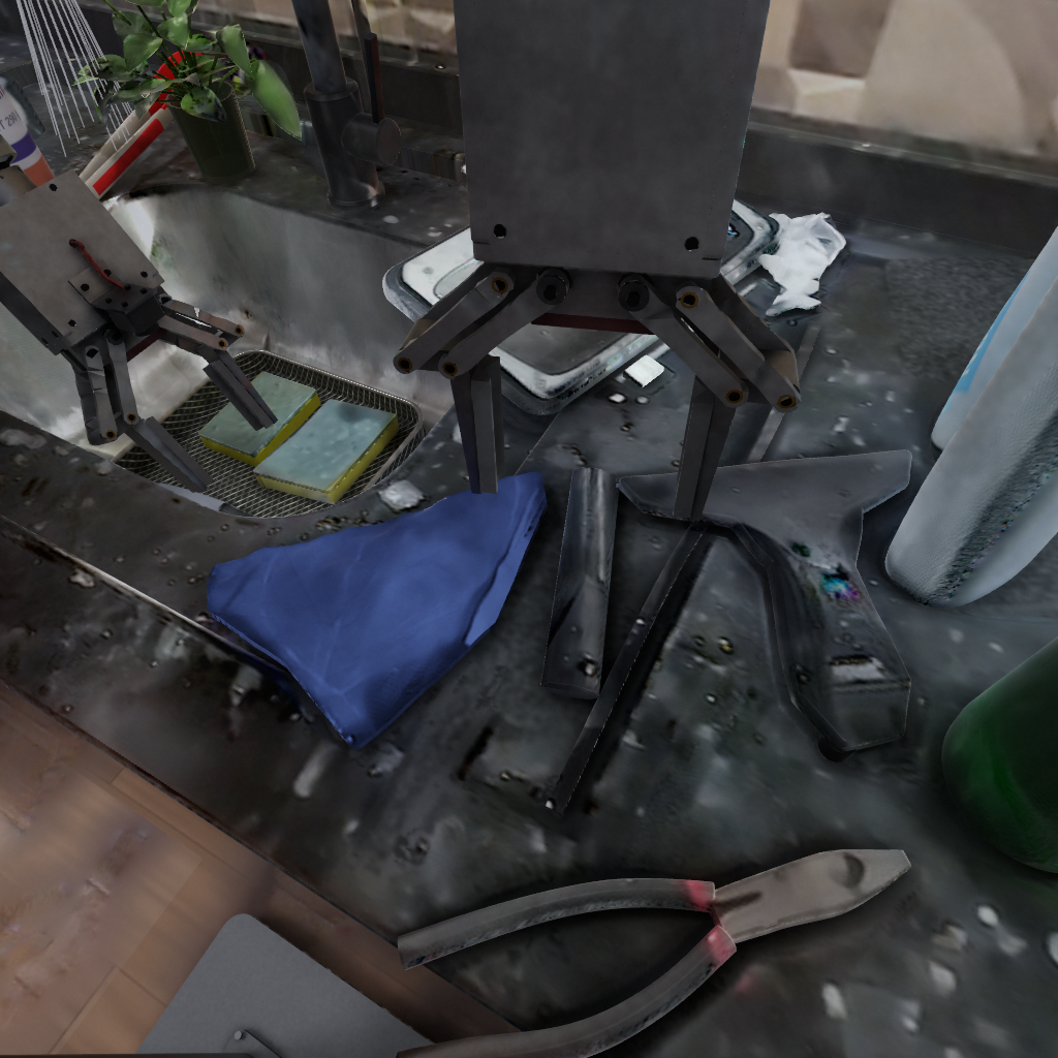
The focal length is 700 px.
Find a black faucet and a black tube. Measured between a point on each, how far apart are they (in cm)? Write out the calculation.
Black faucet: pixel (362, 137), depth ~ 58.9 cm
Black tube: pixel (591, 486), depth ~ 39.1 cm
Difference in the image plane ~ 35.2 cm
Depth difference = 58.9 - 39.1 = 19.8 cm
Total distance = sqrt(difference in the image plane**2 + depth difference**2) = sqrt(35.2**2 + 19.8**2) = 40.4 cm
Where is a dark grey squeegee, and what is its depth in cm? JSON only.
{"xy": [833, 623], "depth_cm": 33.2}
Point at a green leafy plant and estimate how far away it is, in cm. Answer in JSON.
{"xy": [217, 115], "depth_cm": 61.7}
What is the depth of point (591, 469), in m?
0.398
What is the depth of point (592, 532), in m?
0.372
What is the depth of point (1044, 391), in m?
0.250
